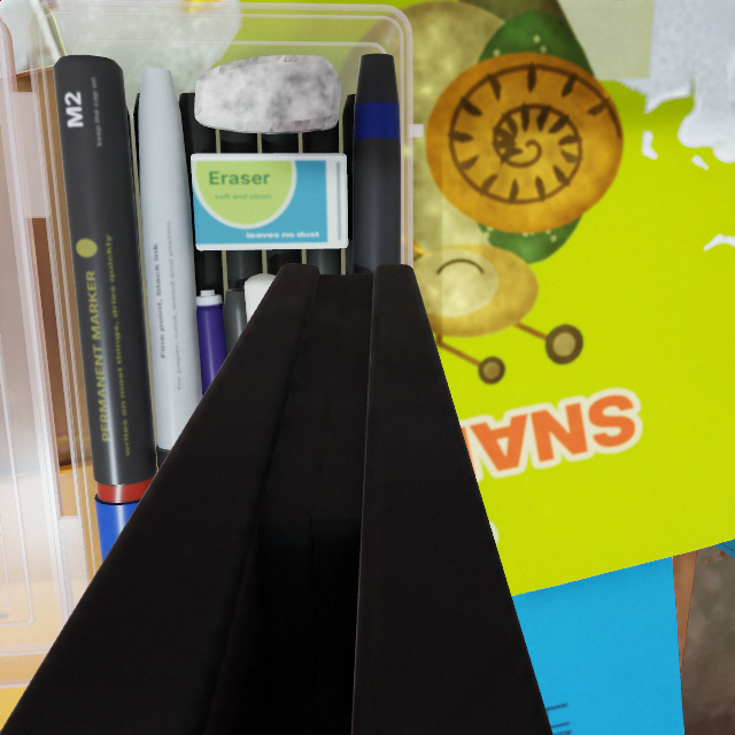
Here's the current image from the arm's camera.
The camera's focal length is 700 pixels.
[request] Given 8 cm, is the smudged whitish eraser at x=294, y=105 nearer the camera than that? (yes/no)
[reply] no
[request] What's the distance to the point at x=551, y=242 from the camera position, in cm? Tell me briefly.
[reply] Depth: 19.6 cm.
[request] Quick one: depth of the permanent marker at x=130, y=445, in cm? Tell me briefly.
[reply] The camera is 16.8 cm from the permanent marker at x=130, y=445.
[request] Report the depth value at the point at x=129, y=254. [cm] Tell me briefly.
[reply] I'd say 16.2 cm.
[request] Depth check: which is nearer the camera, the point at x=586, y=651 or the point at x=592, y=102? Tell me briefly.
[reply] The nearer one is the point at x=592, y=102.
